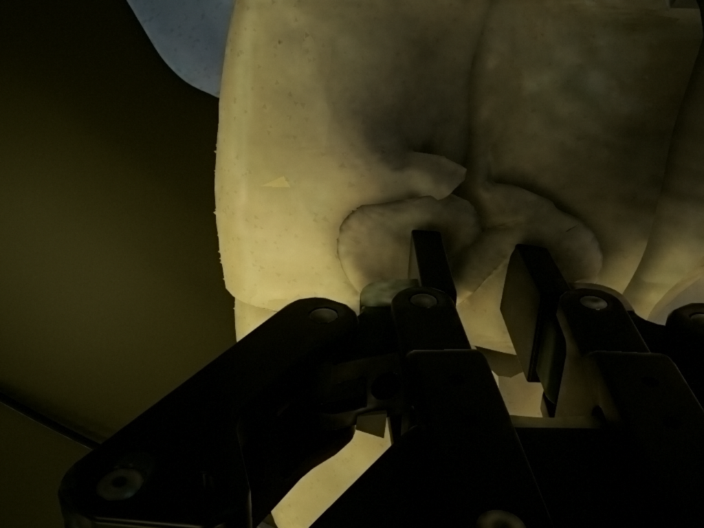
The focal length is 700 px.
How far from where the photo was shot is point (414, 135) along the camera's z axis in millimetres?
163

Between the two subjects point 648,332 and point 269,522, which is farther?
point 269,522

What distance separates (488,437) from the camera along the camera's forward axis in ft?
0.298

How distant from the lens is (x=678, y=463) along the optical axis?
0.286ft

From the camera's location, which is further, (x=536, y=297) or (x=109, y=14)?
(x=109, y=14)

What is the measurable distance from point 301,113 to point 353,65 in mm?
17

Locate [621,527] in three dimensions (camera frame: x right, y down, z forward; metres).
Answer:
(0.033, 0.032, 0.087)

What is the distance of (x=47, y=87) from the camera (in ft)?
1.350

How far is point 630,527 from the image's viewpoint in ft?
0.284

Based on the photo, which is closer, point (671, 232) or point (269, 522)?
point (671, 232)

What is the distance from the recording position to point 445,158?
0.160 metres

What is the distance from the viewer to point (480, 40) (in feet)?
0.512

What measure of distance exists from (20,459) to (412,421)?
516 millimetres

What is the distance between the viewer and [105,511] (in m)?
0.084

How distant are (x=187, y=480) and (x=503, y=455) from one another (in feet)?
0.131

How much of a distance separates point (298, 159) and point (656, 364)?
0.093 m

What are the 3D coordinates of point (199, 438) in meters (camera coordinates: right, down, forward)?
(-0.021, 0.024, 0.095)
